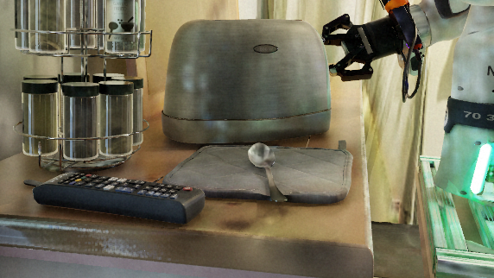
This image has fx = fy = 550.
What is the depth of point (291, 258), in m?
0.48
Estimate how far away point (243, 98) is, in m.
0.81
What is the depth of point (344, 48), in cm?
108.3
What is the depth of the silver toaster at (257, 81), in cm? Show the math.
True span ≈ 26.1 cm
Opposite edges: (165, 81), (329, 81)
Span in pixels = 329 - 165 = 164 px
Depth = focal length · true span / span in pixels = 550 · 26.1 / 164 = 87.5 cm
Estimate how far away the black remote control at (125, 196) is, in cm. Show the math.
True span ≈ 17.5 cm
Opposite edges: (37, 185), (203, 207)
Span in pixels = √((203 - 37)² + (207 - 185)²) = 167 px
Depth = focal length · true span / span in pixels = 550 · 17.5 / 167 = 57.6 cm
